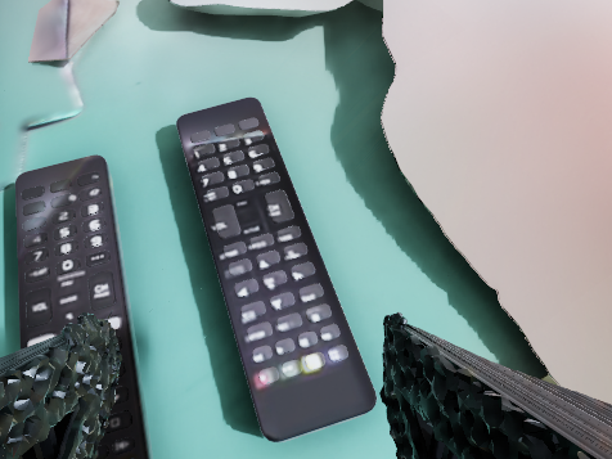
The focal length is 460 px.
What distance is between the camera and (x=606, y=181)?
217 millimetres

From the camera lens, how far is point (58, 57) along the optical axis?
27.0 cm

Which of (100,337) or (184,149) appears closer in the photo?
(100,337)

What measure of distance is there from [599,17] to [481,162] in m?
0.104

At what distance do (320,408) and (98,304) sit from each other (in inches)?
3.96

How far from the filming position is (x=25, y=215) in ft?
0.668

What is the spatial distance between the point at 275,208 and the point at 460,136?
0.308 feet

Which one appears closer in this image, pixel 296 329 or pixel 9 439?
pixel 9 439

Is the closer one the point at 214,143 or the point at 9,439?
the point at 9,439

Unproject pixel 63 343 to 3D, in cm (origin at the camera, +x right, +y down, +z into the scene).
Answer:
(-4.4, 2.1, 7.8)

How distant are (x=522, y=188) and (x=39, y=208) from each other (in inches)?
8.74

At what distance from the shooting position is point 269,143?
0.229 m

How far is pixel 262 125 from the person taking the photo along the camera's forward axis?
0.769 feet

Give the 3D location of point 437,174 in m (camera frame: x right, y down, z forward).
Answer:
(0.059, -0.025, 0.217)

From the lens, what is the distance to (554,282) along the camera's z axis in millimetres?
199

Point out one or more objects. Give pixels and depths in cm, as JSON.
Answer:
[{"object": "black remote", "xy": [260, 280], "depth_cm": 19.4}, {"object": "folded paper scrap", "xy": [76, 7], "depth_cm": 29.8}]

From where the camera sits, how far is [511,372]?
0.220ft

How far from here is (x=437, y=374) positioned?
74 mm
